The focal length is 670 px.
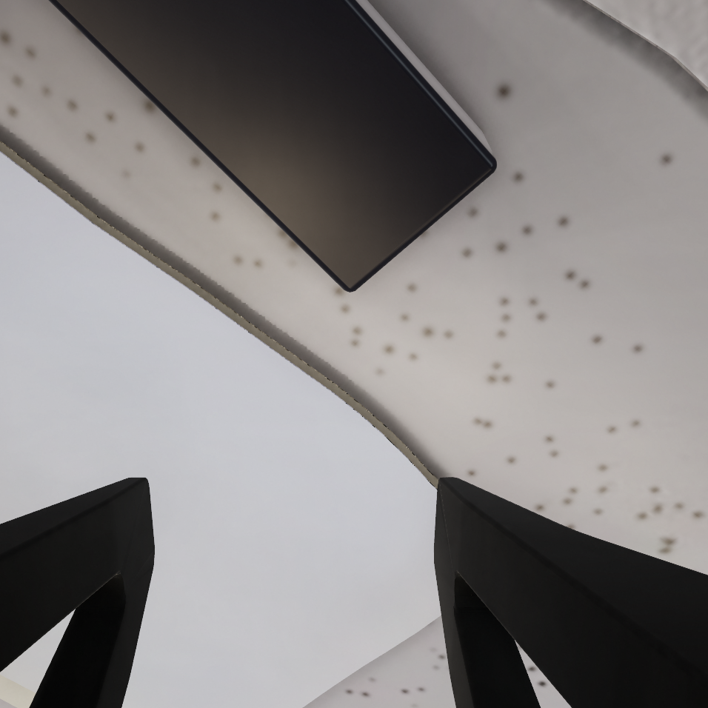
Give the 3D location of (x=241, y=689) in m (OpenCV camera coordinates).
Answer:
(-0.035, 0.103, 0.210)

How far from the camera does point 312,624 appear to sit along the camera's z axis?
19.4 cm

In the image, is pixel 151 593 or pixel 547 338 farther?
pixel 151 593

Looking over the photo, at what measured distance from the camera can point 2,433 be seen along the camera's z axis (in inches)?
6.70

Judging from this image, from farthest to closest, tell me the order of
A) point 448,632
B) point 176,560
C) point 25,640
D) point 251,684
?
point 251,684, point 176,560, point 448,632, point 25,640

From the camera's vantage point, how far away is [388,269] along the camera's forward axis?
147 mm

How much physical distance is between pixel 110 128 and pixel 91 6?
1.49 inches

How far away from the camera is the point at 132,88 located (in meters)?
0.132

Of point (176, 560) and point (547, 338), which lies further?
point (176, 560)

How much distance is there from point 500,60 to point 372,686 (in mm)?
182

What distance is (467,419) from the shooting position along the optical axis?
0.538 feet

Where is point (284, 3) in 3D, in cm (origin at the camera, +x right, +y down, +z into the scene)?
(-1.0, -5.3, 9.9)

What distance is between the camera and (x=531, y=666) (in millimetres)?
203

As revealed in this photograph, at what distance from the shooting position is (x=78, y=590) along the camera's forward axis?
7.1 centimetres

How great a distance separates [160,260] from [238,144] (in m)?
0.047

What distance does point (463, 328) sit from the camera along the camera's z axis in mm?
152

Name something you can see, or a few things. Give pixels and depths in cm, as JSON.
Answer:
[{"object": "black bar", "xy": [292, 61], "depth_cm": 10.3}]
